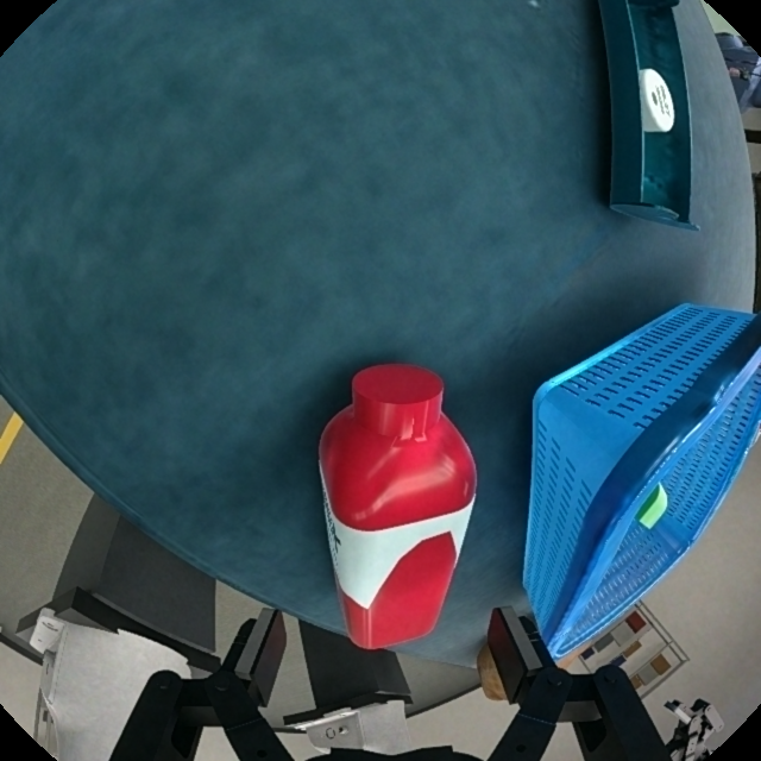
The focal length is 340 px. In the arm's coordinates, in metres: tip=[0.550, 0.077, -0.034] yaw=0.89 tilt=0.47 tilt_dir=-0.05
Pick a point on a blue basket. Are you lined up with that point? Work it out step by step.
Blue basket: pixel (601, 465)
Going straight down, the gripper lands at: (374, 584)
Offset right in the picture ≈ 0.097 m
Offset up in the picture ≈ 0.052 m
Picture right, in the arm's axes = (cos(yaw), sin(yaw)) = (cos(0.89), sin(0.89)) = (0.629, 0.777)
Picture up, in the arm's axes = (-sin(yaw), cos(yaw)) = (-0.777, 0.629)
Move = offset right × picture right + offset up × picture up = 0.097 × (0.629, 0.777) + 0.052 × (-0.777, 0.629) = (0.021, 0.108) m
Target = tip + move = (0.550, 0.077) + (0.021, 0.108) = (0.571, 0.185) m
Distance to move = √(0.021² + 0.108²) = 0.110 m
Lined up (within 0.02 m)? 0.110 ≥ 0.02, so no
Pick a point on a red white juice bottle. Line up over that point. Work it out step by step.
Red white juice bottle: pixel (428, 480)
Going straight down, the gripper lands at: (374, 584)
Offset right in the picture ≈ 0.022 m
Offset up in the picture ≈ 0.055 m
Picture right, in the arm's axes = (cos(yaw), sin(yaw)) = (cos(0.89), sin(0.89)) = (0.629, 0.777)
Picture up, in the arm's axes = (-sin(yaw), cos(yaw)) = (-0.777, 0.629)
Move = offset right × picture right + offset up × picture up = 0.022 × (0.629, 0.777) + 0.055 × (-0.777, 0.629) = (-0.029, 0.052) m
Target = tip + move = (0.550, 0.077) + (-0.029, 0.052) = (0.521, 0.129) m
Distance to move = √((-0.029)² + 0.052²) = 0.060 m
Lined up already (within 0.02 m)? 0.060 ≥ 0.02, so no
